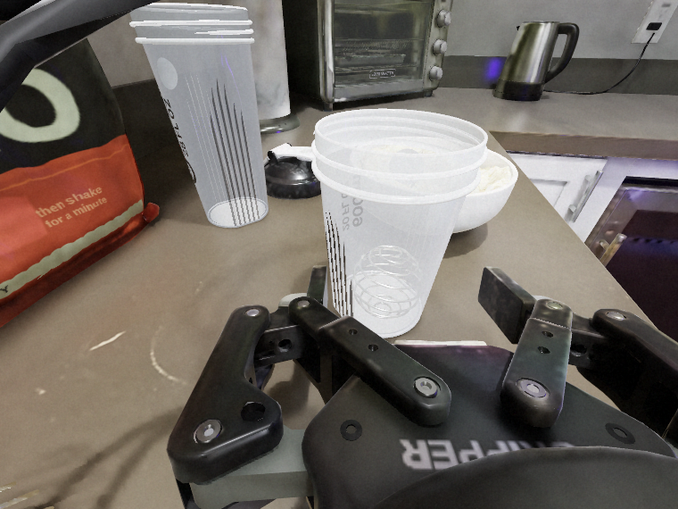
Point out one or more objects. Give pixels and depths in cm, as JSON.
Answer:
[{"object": "steel electric kettle", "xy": [529, 88], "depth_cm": 89.6}, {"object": "translucent plastic cup", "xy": [392, 164], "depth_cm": 12.0}, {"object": "tall clear shaker cup", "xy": [230, 163], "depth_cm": 27.5}]

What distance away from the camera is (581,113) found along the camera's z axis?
78.4 centimetres

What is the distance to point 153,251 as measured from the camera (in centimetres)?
28.4

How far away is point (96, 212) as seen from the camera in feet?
0.82

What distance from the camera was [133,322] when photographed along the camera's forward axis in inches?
8.44

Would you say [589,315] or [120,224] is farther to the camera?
[120,224]

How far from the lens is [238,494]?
0.07 metres

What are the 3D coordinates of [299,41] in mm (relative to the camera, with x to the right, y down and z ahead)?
(-103, -551, 749)

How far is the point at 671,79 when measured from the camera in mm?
1010

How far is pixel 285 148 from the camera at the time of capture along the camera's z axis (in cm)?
38.8

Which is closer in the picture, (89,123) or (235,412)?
(235,412)

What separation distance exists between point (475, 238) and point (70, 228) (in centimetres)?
36.8

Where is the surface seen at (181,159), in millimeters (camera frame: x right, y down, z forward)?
(-265, -159, 485)

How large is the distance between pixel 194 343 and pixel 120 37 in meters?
0.53

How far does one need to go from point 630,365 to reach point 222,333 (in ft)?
0.47

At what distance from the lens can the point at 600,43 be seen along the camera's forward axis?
3.279 feet

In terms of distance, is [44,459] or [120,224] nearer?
[44,459]

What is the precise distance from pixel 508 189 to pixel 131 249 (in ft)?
1.17
